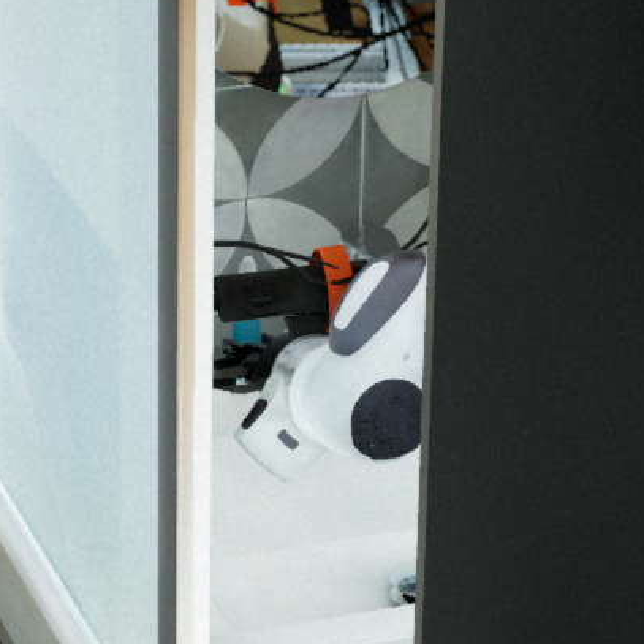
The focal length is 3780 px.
(1) What's the camera depth reading for the spot at pixel (437, 312)? Round it. Write numbers in words.
Solution: one hundred eighty-four centimetres
(2) how far apart the spot at pixel (405, 152) and the spot at pixel (409, 428)
Round it. Write numbers in words.
Solution: forty-eight centimetres
(3) depth from camera for the spot at pixel (409, 428)
Round it. Write numbers in words.
Solution: three hundred ten centimetres
(4) Camera-to-spot at pixel (606, 114) range? Round it. Write numbers in words.
Solution: one hundred sixty-one centimetres
(5) Identify whichever of the spot at pixel (405, 152) and the spot at pixel (589, 564) lies farther from the camera.
Solution: the spot at pixel (405, 152)
(6) The spot at pixel (606, 114) is how far from the spot at pixel (347, 203)? Round it. Write numbers in words.
Solution: one hundred ninety-one centimetres
(7) nearer the camera? the spot at pixel (347, 203) or the spot at pixel (483, 19)
Solution: the spot at pixel (483, 19)
